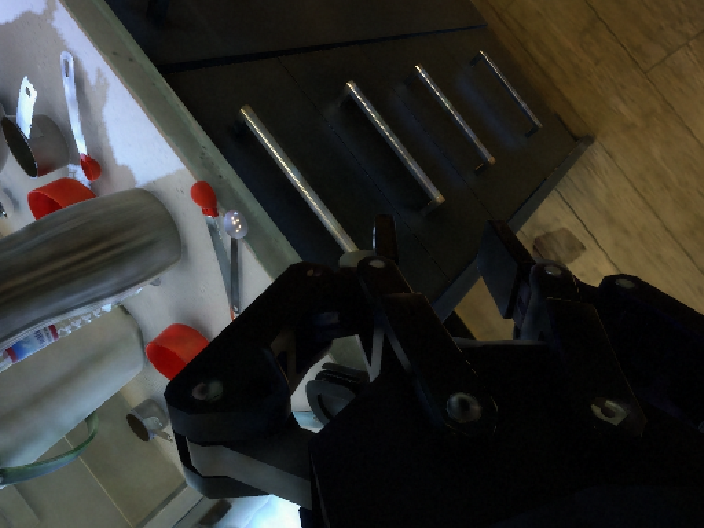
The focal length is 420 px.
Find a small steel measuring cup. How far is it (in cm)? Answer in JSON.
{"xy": [39, 134], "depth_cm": 40.1}
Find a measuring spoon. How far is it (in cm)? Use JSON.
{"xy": [69, 84], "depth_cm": 35.4}
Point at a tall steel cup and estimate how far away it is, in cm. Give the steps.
Position in the image: (128, 235)
Endpoints: (53, 211), (96, 307)
Size in pixels = √((96 - 53)² + (307 - 211)²) = 105 px
Physical size ≈ 7.9 cm
Distance = focal length · physical size / size in pixels = 420 · 7.9 / 105 = 31.6 cm
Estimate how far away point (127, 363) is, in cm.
54.7
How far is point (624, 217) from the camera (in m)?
0.984
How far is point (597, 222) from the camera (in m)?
1.023
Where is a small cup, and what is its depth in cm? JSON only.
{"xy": [149, 411], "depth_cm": 64.0}
